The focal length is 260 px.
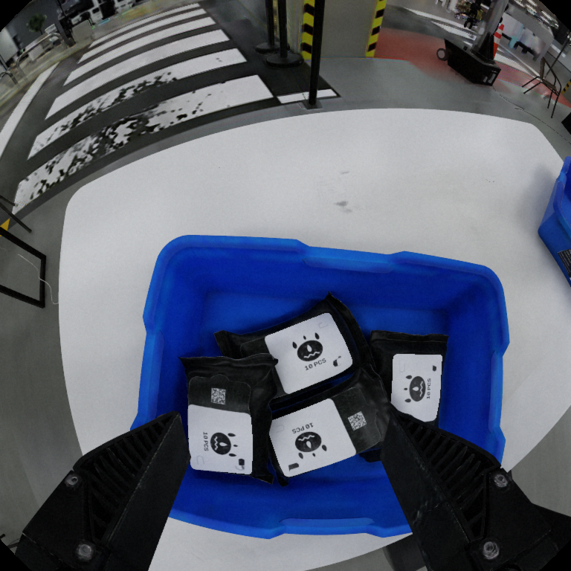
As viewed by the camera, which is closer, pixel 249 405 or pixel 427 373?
pixel 249 405

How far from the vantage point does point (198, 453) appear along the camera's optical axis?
182 millimetres

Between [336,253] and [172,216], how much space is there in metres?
0.212

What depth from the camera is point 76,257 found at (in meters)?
0.286

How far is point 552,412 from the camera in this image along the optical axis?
0.706 feet

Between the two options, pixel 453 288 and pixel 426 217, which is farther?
pixel 426 217

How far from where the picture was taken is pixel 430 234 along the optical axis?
0.296 meters

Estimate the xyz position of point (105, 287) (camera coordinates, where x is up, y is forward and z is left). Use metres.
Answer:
(-0.002, 0.273, 0.222)

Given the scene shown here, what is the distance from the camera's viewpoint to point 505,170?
1.134ft

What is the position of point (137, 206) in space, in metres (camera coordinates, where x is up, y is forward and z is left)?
(0.107, 0.308, 0.200)

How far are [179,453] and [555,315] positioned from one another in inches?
20.01

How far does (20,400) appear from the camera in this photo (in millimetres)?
846

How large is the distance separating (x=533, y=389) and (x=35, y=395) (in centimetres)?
186.5

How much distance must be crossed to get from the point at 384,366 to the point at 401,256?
0.098 metres

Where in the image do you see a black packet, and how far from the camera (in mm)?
(236,430), 182 mm

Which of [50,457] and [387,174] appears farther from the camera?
[50,457]

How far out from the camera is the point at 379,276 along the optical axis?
0.723 ft

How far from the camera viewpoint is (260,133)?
346 millimetres
